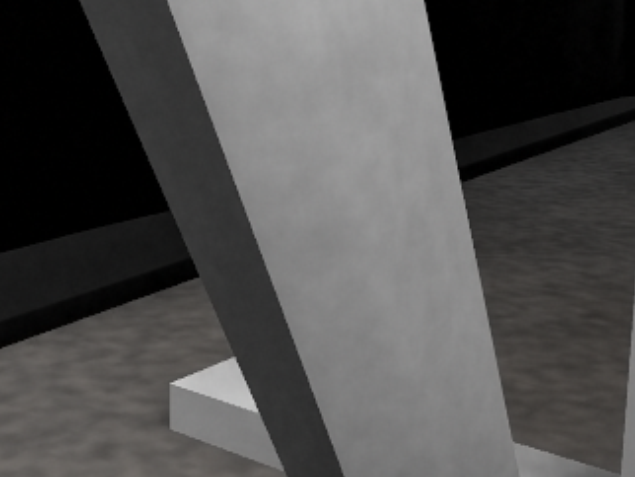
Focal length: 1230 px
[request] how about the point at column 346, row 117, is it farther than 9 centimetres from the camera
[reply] yes
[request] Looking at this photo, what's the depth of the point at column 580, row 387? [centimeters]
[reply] 86.0 centimetres
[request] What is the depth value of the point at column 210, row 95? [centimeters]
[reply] 20.0 centimetres
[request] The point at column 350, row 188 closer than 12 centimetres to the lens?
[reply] no
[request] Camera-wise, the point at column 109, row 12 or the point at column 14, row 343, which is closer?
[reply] the point at column 109, row 12
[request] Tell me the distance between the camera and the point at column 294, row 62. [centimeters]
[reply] 20.7 centimetres
